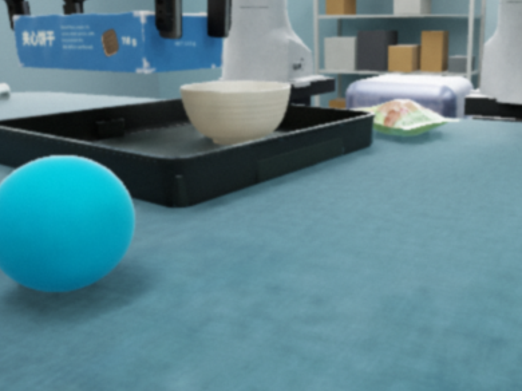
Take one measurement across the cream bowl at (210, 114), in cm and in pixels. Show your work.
Physical span ≈ 10.2 cm
Edges: (186, 113), (285, 113)
Span in pixels = 285 - 186 = 99 px
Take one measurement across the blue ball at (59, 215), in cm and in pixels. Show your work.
Physical span ≈ 6.2 cm
Edges: (59, 155), (59, 291)
Span in pixels = 291 - 155 = 136 px
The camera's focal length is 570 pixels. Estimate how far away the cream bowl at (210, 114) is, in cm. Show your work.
Distance = focal length × physical span / span in pixels = 570 × 10.2 / 99 = 58.7 cm
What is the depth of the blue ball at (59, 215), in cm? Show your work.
Distance = focal length × physical span / span in pixels = 570 × 6.2 / 136 = 26.0 cm
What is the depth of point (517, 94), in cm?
80.6
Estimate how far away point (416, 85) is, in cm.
101.5
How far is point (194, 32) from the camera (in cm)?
53.9
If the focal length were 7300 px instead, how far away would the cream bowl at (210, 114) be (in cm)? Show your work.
Distance = focal length × physical span / span in pixels = 7300 × 10.2 / 99 = 752.1 cm
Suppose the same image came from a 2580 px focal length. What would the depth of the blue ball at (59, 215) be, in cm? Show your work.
Distance = focal length × physical span / span in pixels = 2580 × 6.2 / 136 = 117.6 cm
